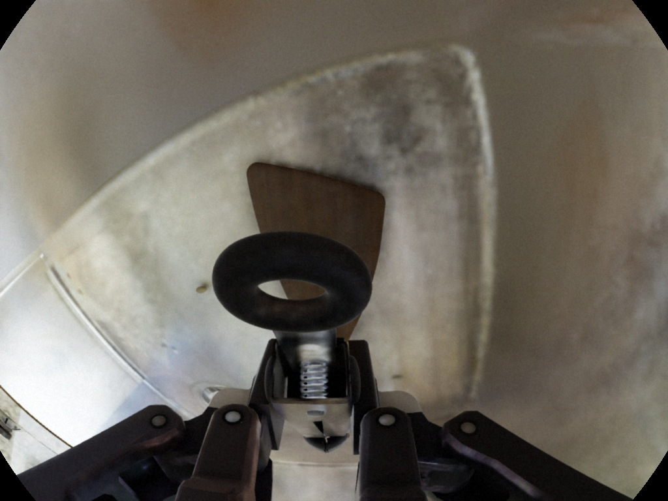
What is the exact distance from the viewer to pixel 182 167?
128 millimetres

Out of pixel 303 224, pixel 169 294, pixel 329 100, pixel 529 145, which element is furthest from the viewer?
pixel 169 294

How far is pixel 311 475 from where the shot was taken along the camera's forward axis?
40.4 centimetres

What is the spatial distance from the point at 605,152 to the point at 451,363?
0.21 meters

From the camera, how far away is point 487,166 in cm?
11.4

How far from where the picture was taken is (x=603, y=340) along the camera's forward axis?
0.156 ft

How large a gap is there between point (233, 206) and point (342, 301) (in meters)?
0.12

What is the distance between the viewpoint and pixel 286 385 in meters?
0.09

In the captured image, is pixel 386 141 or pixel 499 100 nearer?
pixel 499 100

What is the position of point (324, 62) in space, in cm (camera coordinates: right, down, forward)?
(-0.4, -7.8, 9.2)

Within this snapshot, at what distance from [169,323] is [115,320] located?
0.09 m

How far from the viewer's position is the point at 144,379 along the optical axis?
0.28 m

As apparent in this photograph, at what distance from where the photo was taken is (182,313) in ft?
0.63

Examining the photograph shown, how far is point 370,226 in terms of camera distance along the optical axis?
0.13 m

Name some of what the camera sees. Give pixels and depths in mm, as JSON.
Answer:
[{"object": "utensil", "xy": [293, 257], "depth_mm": 30}]

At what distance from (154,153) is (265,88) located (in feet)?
0.25

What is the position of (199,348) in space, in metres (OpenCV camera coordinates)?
(-0.126, 0.091, 0.218)

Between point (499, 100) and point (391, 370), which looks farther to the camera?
point (391, 370)
